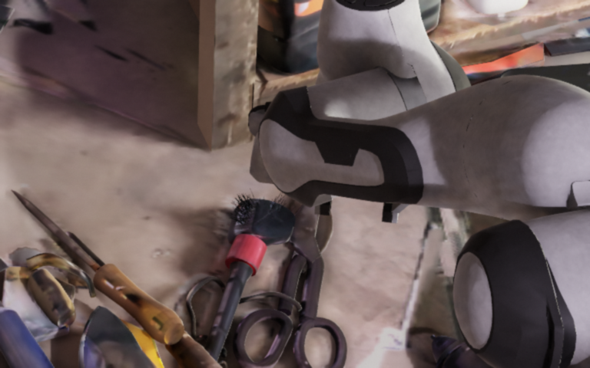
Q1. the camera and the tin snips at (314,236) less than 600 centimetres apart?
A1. Yes

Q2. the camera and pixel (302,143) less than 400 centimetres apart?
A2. Yes

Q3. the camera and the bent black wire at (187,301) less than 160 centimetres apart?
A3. No

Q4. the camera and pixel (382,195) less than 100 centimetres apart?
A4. No

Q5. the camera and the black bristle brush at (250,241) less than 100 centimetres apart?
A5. No

